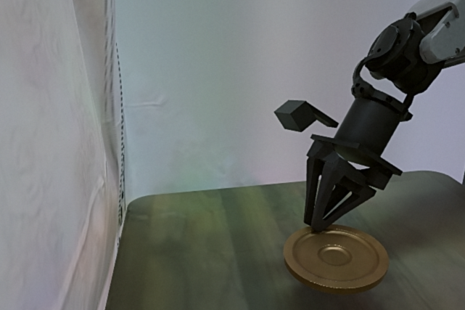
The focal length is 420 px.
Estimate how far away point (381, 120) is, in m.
0.46
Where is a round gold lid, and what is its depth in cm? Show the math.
Pixel: (307, 253)
Opposite edges: (283, 259), (388, 259)
Apparent size = 388 - 283 = 105 px
Real size ≈ 11.0 cm
Distance from the camera = focal length * real size / apparent size = 420 * 11.0 / 105 = 44.0 cm
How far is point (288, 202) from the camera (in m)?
0.74
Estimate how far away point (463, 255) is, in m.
0.58
